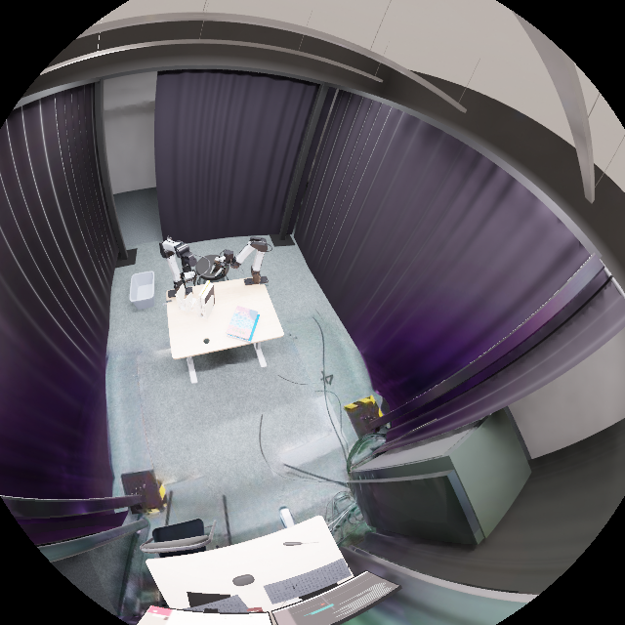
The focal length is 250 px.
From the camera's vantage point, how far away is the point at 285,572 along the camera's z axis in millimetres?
779

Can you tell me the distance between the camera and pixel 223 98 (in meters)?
1.701

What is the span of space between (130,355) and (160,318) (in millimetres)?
509

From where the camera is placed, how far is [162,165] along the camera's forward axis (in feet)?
6.555

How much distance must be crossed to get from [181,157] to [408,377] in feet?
10.251

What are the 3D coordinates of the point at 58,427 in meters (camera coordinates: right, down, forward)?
(-1.447, 0.653, 0.772)

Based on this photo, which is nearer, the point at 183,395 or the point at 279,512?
the point at 279,512

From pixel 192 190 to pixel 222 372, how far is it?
203.9 centimetres

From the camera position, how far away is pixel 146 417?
166.0 centimetres

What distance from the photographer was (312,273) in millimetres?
3217

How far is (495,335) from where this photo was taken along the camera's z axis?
127.1cm

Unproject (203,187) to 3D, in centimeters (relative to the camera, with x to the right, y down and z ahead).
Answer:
(-126.3, -144.5, 246.0)

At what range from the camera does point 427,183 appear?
147.2 centimetres

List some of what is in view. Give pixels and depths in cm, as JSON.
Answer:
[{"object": "light grey expandable bookend", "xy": [183, 306], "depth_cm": 159.7}]

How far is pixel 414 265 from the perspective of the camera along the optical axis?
1770 millimetres

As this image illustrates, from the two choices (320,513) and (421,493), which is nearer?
(421,493)

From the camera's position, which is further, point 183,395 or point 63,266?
point 183,395

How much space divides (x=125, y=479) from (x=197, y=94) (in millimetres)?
3445
